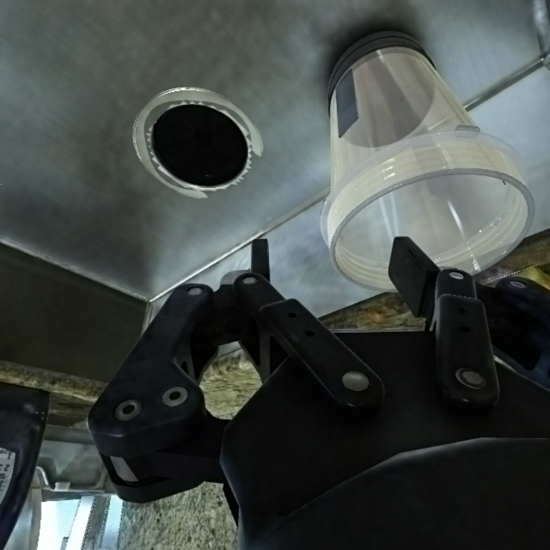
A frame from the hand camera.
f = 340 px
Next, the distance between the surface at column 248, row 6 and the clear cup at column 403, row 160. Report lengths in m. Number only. 0.165
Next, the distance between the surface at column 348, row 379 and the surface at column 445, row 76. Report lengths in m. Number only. 0.280
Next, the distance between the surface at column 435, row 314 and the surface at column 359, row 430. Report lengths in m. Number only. 0.052
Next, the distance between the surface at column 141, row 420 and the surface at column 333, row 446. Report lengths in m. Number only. 0.039
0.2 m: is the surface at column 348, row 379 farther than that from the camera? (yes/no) No
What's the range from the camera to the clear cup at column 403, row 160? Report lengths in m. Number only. 0.148
